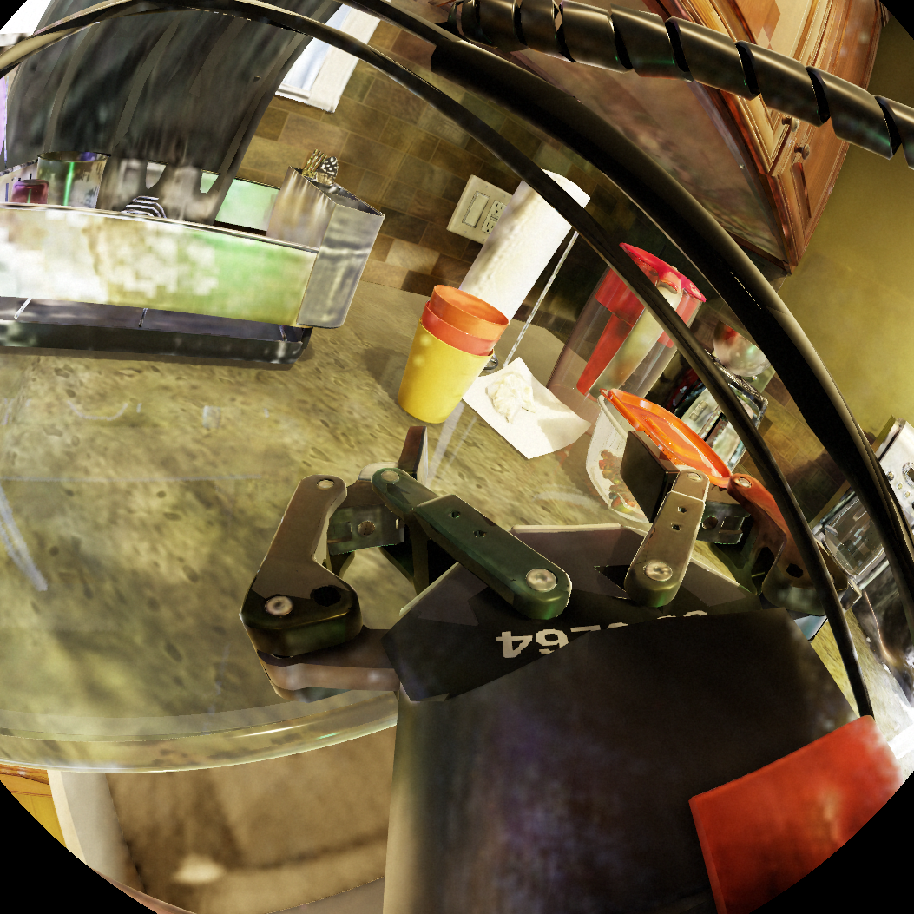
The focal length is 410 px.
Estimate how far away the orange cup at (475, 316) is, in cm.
35.9
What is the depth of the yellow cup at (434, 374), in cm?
39.1
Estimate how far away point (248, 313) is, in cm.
28.9
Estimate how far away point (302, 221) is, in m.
0.338
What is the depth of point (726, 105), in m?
0.336
